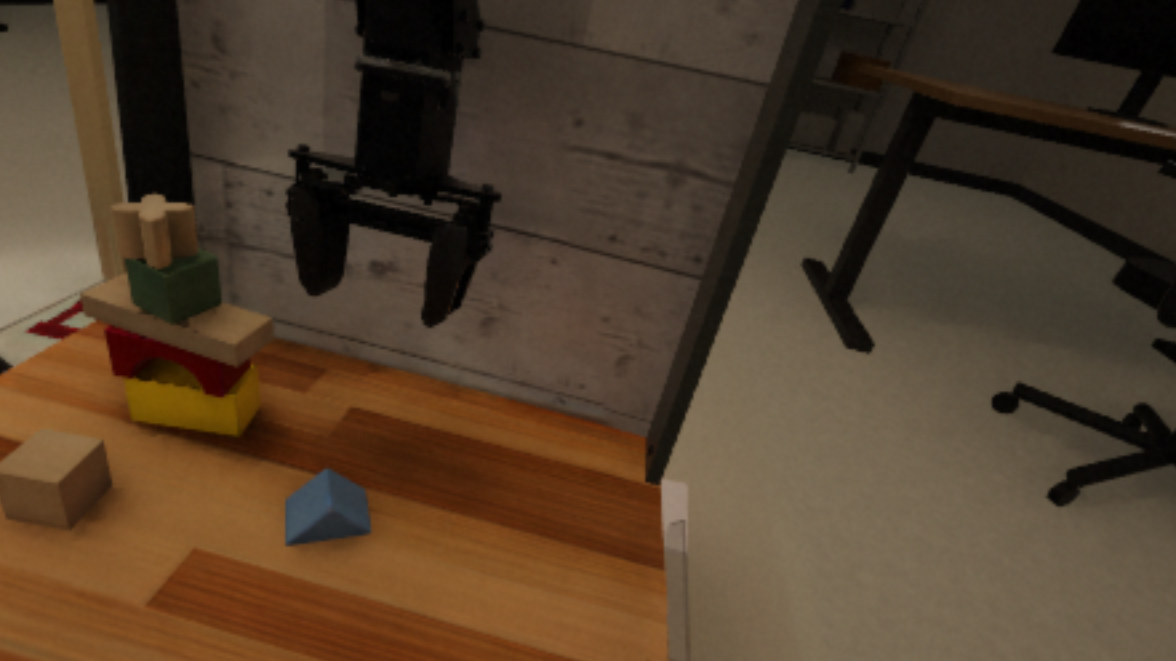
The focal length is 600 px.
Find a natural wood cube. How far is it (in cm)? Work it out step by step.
Position in the image: (54, 481)
Endpoints: (42, 524), (59, 432)
Apparent size = sqrt((59 - 42)^2 + (524 - 432)^2) = 94 px
Actual size ≈ 4.1 cm
Depth = focal length * actual size / apparent size = 600 * 4.1 / 94 = 26.2 cm
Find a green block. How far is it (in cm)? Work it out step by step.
Position in the image: (188, 286)
Endpoints: (171, 258), (180, 321)
Apparent size = sqrt((180 - 171)^2 + (321 - 258)^2) = 64 px
Actual size ≈ 3.1 cm
Depth = focal length * actual size / apparent size = 600 * 3.1 / 64 = 29.1 cm
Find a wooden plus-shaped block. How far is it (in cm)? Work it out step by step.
Position in the image: (169, 238)
Endpoints: (150, 194), (160, 268)
Apparent size = sqrt((160 - 150)^2 + (268 - 194)^2) = 75 px
Actual size ≈ 3.6 cm
Depth = focal length * actual size / apparent size = 600 * 3.6 / 75 = 28.8 cm
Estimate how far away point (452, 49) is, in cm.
25.3
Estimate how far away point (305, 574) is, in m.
0.275
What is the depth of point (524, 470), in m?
0.357
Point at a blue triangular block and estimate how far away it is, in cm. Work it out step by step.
Position in the image: (318, 505)
Endpoints: (320, 475), (329, 540)
Apparent size = sqrt((329 - 320)^2 + (540 - 475)^2) = 66 px
Actual size ≈ 3.2 cm
Depth = focal length * actual size / apparent size = 600 * 3.2 / 66 = 29.1 cm
